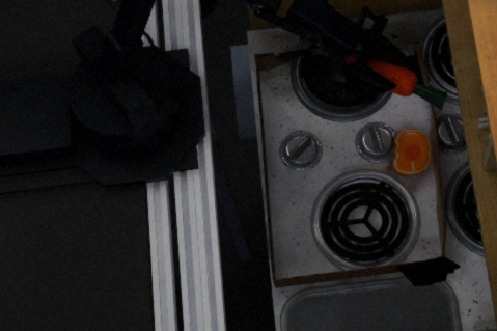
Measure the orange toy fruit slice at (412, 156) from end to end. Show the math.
Physical size: about 6.1 cm
Edge pixels: (412, 128), (412, 176)
Size in pixels = 176 - 128 = 48 px
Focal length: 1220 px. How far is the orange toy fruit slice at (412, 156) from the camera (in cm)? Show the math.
Depth = focal length * physical size / size in pixels = 1220 * 6.1 / 48 = 155.0 cm
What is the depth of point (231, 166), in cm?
219.7
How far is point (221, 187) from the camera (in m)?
1.762
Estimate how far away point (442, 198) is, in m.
1.472
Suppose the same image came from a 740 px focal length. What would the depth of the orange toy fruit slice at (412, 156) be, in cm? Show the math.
Depth = focal length * physical size / size in pixels = 740 * 6.1 / 48 = 94.0 cm
